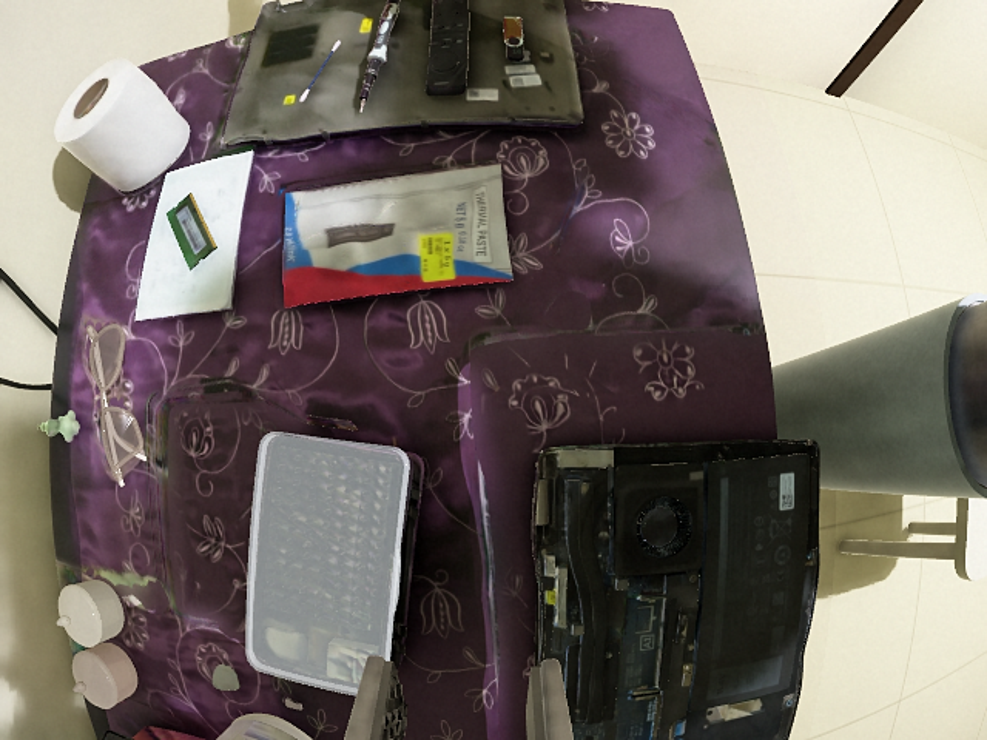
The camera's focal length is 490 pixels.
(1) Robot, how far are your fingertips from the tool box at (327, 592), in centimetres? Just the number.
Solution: 18.3
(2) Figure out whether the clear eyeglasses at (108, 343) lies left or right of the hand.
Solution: left
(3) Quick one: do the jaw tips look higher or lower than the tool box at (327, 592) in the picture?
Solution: lower
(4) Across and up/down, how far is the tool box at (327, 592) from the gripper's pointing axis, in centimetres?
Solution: left by 9.0, down by 10.7
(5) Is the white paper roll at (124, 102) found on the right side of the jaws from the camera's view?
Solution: no
